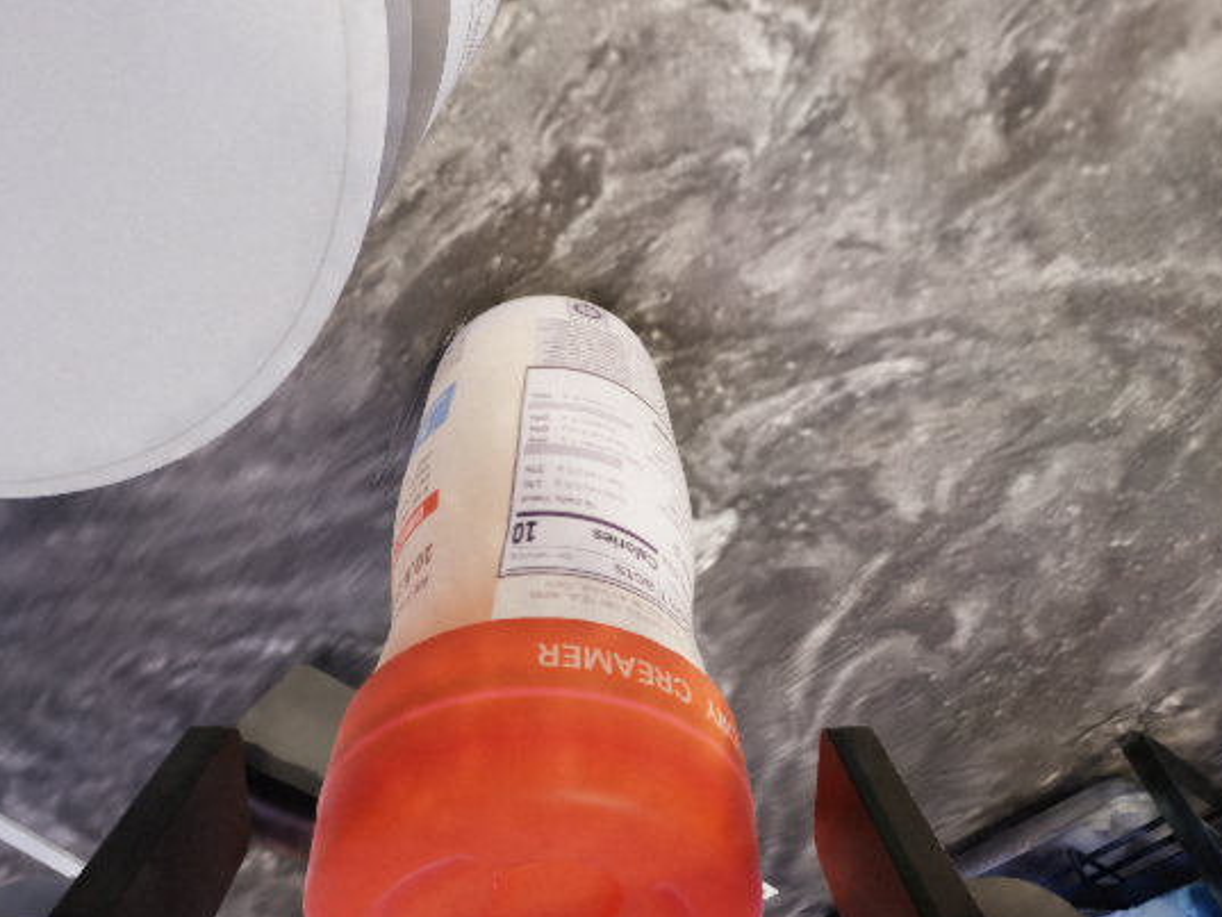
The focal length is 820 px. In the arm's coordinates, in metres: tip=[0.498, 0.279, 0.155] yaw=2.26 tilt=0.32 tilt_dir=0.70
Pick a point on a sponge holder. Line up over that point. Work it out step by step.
Sponge holder: at (1214, 858)
Where the gripper would land: (547, 341)
Error right in the image ≈ 0.254 m
Error up in the image ≈ -0.192 m
Image right, in the arm's axes = (cos(yaw), sin(yaw)) = (cos(2.26), sin(2.26)) = (-0.636, 0.772)
Image up, in the arm's axes = (-sin(yaw), cos(yaw)) = (-0.772, -0.636)
Move = error right · image right + error up · image up = 0.254 · (-0.636, 0.772) + (-0.192) · (-0.772, -0.636) = (-0.013, 0.318) m
Target = tip + move = (0.498, 0.279) + (-0.013, 0.318) = (0.485, 0.597) m
Distance to move = √((-0.013)² + 0.318²) = 0.318 m
Lined up before moving (within 0.02 m)? 0.318 ≥ 0.02, so no
